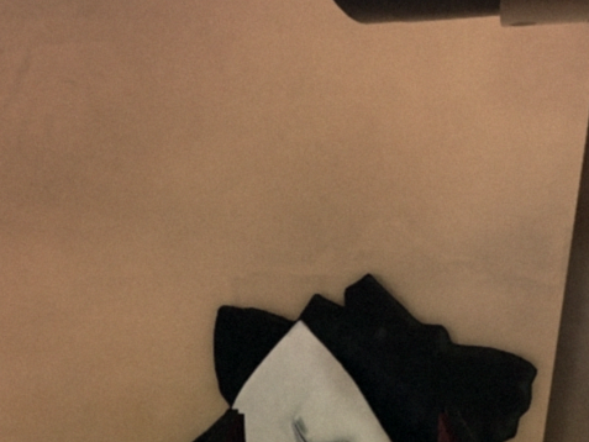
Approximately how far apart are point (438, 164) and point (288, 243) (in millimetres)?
159

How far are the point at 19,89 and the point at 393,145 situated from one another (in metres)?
0.337

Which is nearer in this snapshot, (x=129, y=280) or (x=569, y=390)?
(x=129, y=280)

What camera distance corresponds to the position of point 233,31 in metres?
0.275

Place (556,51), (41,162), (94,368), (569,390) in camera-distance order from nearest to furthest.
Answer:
(556,51) < (41,162) < (94,368) < (569,390)

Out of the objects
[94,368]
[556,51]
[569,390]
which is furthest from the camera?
[569,390]

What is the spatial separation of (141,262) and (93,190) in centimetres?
7.9

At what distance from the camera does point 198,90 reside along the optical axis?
0.289 metres

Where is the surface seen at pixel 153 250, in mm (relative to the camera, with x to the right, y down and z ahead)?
(-125, 27, 321)

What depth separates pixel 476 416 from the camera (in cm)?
25.3

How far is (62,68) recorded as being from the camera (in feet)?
1.010

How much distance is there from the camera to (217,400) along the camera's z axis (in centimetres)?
33.6

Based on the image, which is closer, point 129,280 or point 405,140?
point 405,140

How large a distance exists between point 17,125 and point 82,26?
10.7 cm

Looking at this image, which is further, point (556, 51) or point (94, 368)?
point (94, 368)

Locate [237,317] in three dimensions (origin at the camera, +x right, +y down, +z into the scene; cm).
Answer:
(-4.6, 9.2, 30.8)

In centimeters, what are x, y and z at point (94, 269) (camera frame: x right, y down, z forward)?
(-18.2, 4.6, 33.5)

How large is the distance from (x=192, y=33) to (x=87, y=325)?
0.295m

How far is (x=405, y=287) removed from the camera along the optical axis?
28.2 cm

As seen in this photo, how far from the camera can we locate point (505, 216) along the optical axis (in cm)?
25.4

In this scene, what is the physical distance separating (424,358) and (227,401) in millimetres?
197

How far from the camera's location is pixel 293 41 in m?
0.266

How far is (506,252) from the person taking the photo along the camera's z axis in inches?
10.19
